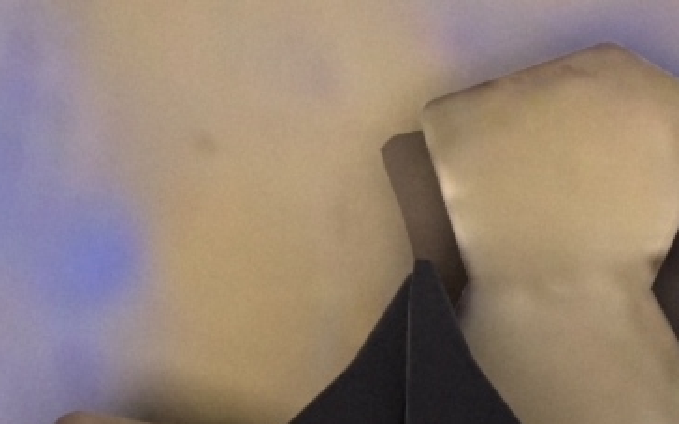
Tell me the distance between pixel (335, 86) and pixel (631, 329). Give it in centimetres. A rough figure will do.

7

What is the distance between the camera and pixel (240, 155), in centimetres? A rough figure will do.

14

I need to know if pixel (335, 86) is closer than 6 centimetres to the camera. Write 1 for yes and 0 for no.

0

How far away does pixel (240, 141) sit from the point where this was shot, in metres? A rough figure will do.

0.14

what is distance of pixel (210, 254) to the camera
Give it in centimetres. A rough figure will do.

14

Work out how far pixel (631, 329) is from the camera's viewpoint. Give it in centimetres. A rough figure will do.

11

